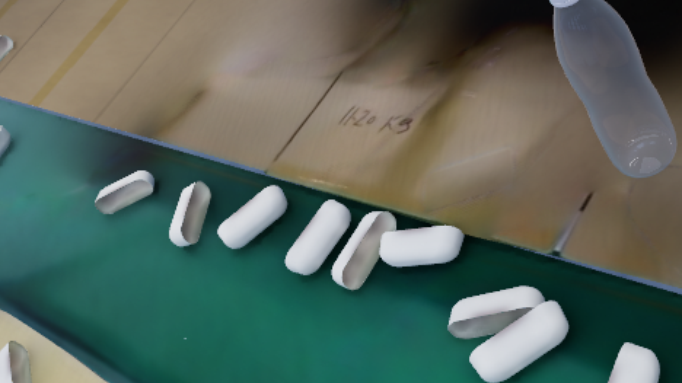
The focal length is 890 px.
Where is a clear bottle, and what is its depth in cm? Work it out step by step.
Location: (590, 45)
Edge pixels: (581, 101), (645, 69)
Size in pixels = √((645 - 581)² + (101 - 69)²) = 72 px
Physical size ≈ 6.9 cm
Distance from the camera = focal length · physical size / size in pixels = 890 · 6.9 / 72 = 85.3 cm
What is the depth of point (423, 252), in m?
1.047
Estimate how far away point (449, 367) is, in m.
0.971
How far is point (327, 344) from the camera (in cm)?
108.0
